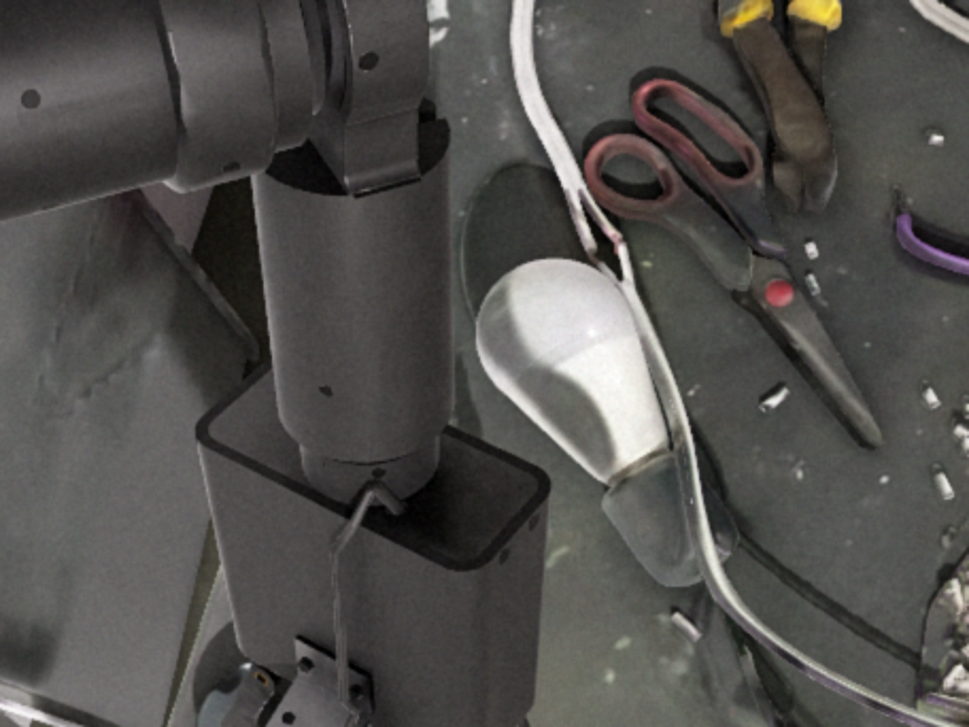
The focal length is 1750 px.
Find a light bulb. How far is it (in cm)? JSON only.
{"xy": [602, 392], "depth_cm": 67.9}
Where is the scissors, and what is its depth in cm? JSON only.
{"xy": [755, 283], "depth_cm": 73.7}
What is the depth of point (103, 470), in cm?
137.3
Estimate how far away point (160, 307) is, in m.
1.446
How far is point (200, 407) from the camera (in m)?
1.538
